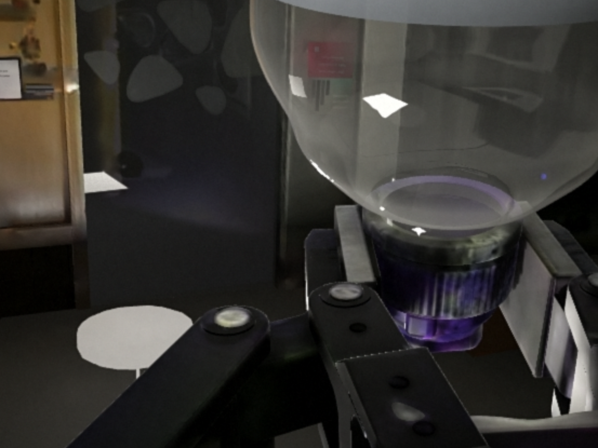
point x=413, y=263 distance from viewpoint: 0.141 meters
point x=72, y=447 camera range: 0.091 meters
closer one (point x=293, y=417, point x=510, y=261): point x=293, y=417
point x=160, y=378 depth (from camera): 0.103 meters
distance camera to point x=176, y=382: 0.102 meters
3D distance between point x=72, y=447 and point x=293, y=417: 0.041 meters
